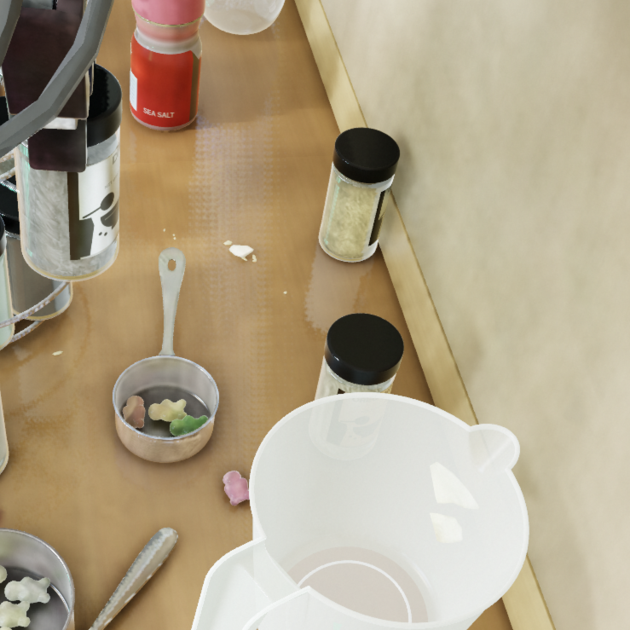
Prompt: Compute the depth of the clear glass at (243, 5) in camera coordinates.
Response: Maybe 927 mm.

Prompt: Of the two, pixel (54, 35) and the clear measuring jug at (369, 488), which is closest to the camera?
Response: Looks like pixel (54, 35).

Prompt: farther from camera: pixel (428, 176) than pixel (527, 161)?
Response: yes

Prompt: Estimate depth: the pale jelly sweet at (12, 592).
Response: Close to 580 mm.

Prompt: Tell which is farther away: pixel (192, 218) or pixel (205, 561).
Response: Pixel (192, 218), I'd say.

